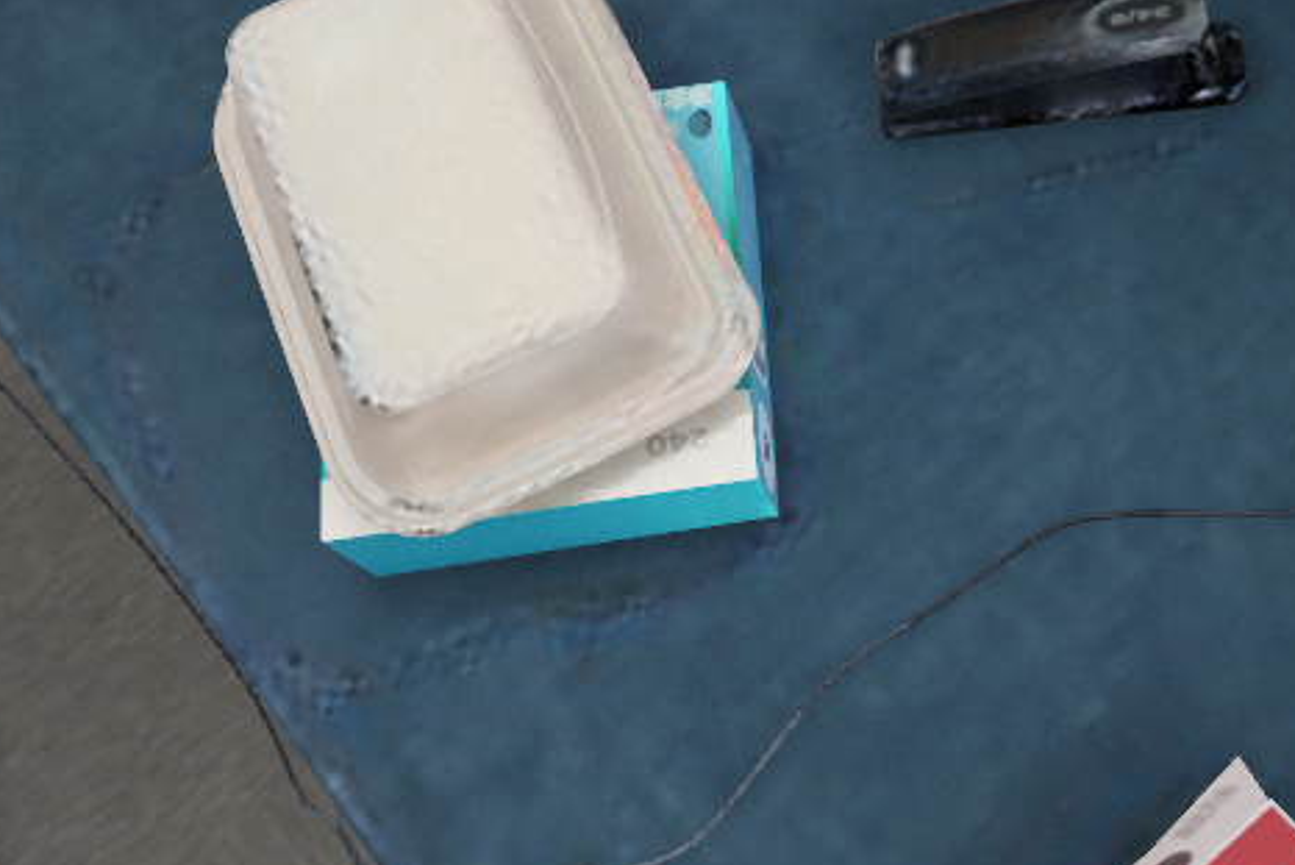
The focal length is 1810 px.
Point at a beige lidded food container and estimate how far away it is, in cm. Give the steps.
Location: (409, 257)
Edges: (269, 312), (667, 122)
Size in the image = sqrt((667 - 269)^2 + (312 - 122)^2) = 441 px
Actual size ≈ 13.9 cm
Distance = focal length * actual size / size in the image = 1810 * 13.9 / 441 = 57.0 cm
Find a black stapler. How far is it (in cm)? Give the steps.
Location: (957, 79)
Edges: (878, 74), (1241, 36)
Size in the image = sqrt((1241 - 878)^2 + (74 - 36)^2) = 365 px
Actual size ≈ 12.8 cm
Distance = focal length * actual size / size in the image = 1810 * 12.8 / 365 = 63.5 cm
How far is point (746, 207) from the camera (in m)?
0.615
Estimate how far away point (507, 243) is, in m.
0.519
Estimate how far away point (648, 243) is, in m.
0.536
